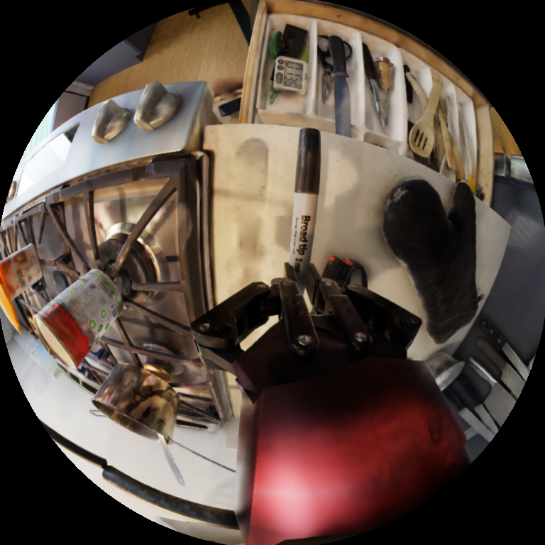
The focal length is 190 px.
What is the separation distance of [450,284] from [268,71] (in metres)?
0.49

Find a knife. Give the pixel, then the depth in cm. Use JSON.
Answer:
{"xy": [345, 107], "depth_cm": 21.9}

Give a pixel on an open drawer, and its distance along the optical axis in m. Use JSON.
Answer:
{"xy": [252, 67], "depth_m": 0.160}

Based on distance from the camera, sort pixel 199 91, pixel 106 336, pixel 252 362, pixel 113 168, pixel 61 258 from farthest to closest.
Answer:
pixel 106 336 > pixel 61 258 > pixel 113 168 > pixel 199 91 > pixel 252 362

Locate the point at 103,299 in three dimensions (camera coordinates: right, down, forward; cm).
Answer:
(-19.4, 3.1, 15.7)

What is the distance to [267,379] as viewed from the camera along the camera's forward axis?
6.1cm

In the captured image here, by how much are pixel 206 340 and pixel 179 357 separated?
216 mm

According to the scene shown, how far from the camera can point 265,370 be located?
65 millimetres

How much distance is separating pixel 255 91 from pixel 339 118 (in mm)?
145

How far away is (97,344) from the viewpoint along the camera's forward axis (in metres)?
0.33

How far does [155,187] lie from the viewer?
20.1 cm

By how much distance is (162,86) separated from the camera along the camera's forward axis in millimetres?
104

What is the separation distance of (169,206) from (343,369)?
0.840 feet

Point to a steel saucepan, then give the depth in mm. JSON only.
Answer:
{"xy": [154, 407], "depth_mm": 206}

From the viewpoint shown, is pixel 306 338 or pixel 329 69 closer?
pixel 306 338

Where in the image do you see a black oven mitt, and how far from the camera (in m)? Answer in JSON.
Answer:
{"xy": [435, 259], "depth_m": 0.176}

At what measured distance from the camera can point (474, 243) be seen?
173 mm

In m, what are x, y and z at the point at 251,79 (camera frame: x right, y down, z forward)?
(-0.030, -0.277, 0.172)

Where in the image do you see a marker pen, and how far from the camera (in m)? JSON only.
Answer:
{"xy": [298, 244], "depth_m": 0.146}

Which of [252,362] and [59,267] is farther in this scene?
[59,267]

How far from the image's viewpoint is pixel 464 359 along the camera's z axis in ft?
1.03

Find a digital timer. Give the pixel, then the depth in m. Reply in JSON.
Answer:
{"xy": [287, 81], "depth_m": 0.215}

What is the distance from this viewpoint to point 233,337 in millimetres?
80
